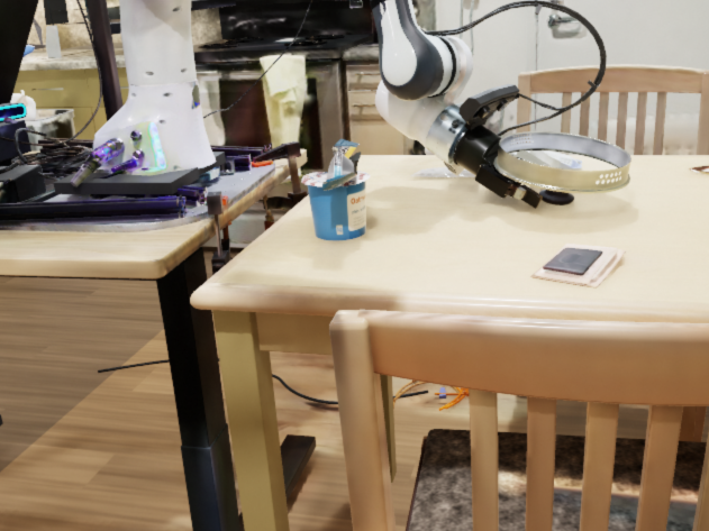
Q: Tell me the distance between the spot at pixel (9, 381) and the blue cup near (334, 206). I need it in centimetres.
A: 177.8
Q: Tell me the distance between the spot at pixel (596, 73) and the chair near (632, 478). I need it in centimetres.
A: 118.9
Q: Tell me the distance between the pink rectangular slab near (585, 265) and the clear glass lid near (605, 167). I need it in centimetres.
A: 37.3
